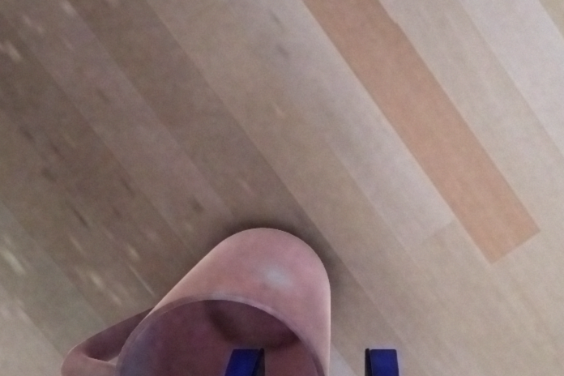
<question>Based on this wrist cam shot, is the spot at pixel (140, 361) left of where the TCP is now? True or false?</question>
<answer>true</answer>
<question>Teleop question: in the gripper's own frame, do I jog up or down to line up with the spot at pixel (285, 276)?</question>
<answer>up</answer>
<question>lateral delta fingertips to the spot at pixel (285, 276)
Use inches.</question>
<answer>left: 0.5</answer>
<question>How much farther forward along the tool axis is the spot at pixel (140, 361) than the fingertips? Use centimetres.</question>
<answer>0.6</answer>
